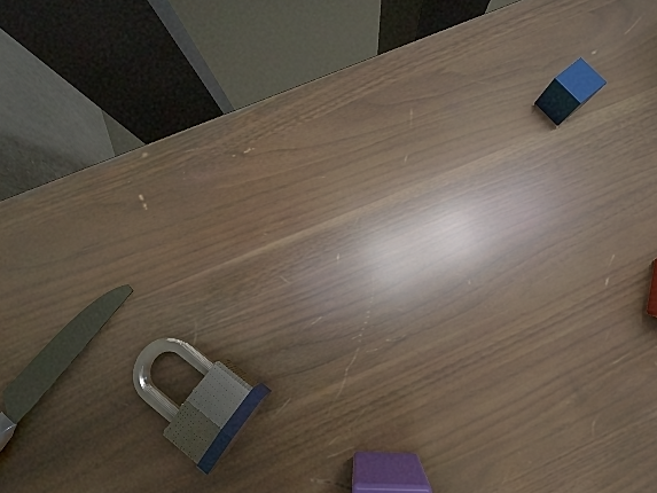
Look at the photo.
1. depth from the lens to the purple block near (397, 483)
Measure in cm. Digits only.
14.5
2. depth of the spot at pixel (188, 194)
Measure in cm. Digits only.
23.9
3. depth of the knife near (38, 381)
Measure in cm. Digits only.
21.4
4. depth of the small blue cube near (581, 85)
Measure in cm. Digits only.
19.9
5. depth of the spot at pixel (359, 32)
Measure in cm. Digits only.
130.9
